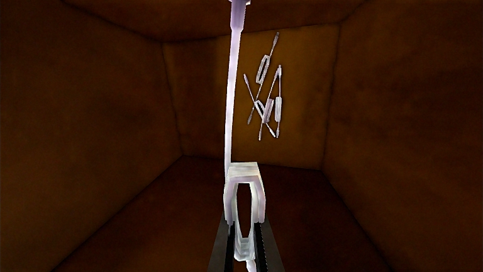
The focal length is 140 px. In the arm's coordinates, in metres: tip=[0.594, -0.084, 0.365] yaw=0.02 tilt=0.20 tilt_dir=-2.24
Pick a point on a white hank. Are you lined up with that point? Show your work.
White hank: at (263, 77)
Spot straight below the gripper: (257, 111)
Offset right in the picture ~ 0.012 m
Offset up in the picture ~ 0.097 m
Picture right, in the arm's axes = (cos(yaw), sin(yaw)) = (cos(0.02), sin(0.02)) = (1.000, 0.020)
Picture up, in the arm's axes = (-sin(yaw), cos(yaw)) = (-0.020, 1.000)
Move = offset right * picture right + offset up * picture up = 0.012 * (1.000, 0.020) + 0.097 * (-0.020, 1.000) = (0.010, 0.097) m
Target = tip + move = (0.594, -0.084) + (0.010, 0.097) = (0.604, 0.013) m
Distance to move = sqrt(0.010**2 + 0.097**2) = 0.098 m
Lined up (within 0.02 m)? 0.098 >= 0.02, so no
